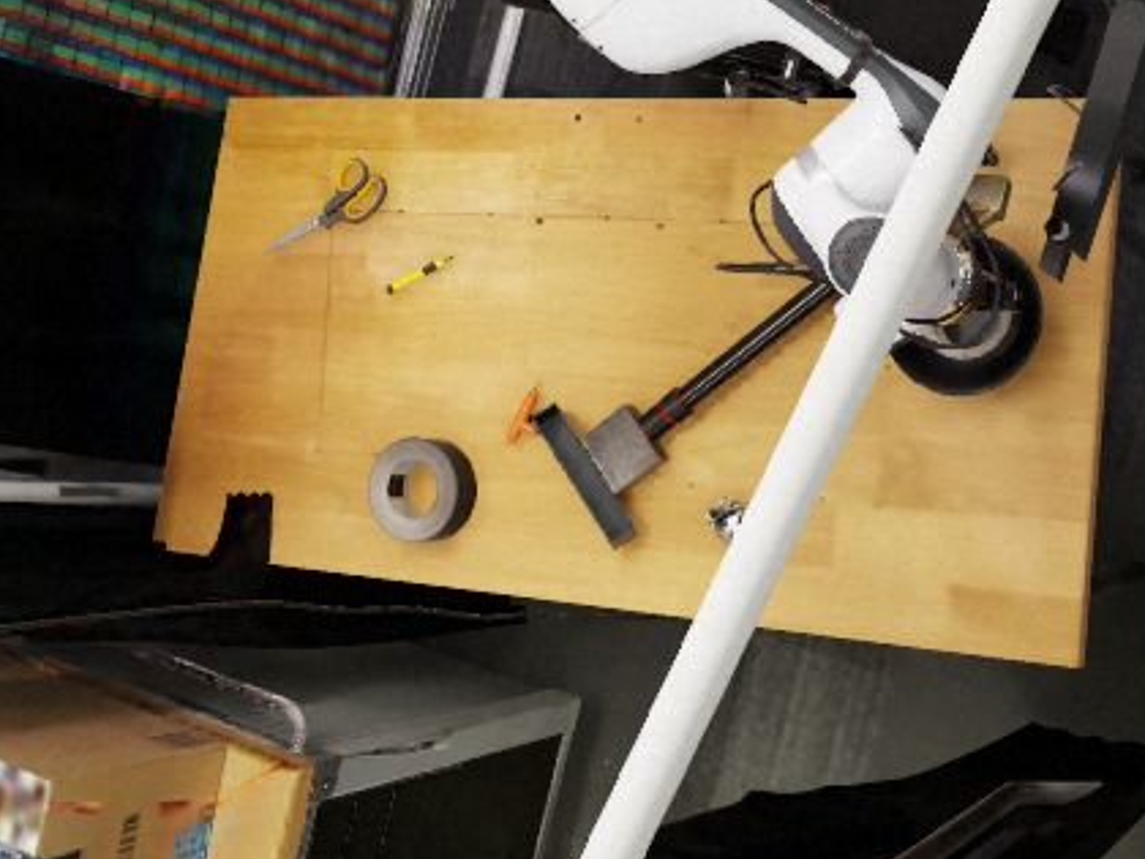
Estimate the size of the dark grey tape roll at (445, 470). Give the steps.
Real size ≈ 13.5 cm
Edges: (368, 489), (477, 489)
Apparent size = 477 - 368 = 109 px
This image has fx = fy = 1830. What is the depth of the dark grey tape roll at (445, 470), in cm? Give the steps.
Depth = focal length · real size / apparent size = 1830 · 13.5 / 109 = 226.7 cm
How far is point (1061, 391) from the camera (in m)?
1.919
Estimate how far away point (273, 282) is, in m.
2.345
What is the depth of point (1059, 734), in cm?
264.2
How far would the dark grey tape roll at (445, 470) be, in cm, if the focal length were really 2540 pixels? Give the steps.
Depth = focal length · real size / apparent size = 2540 · 13.5 / 109 = 314.6 cm
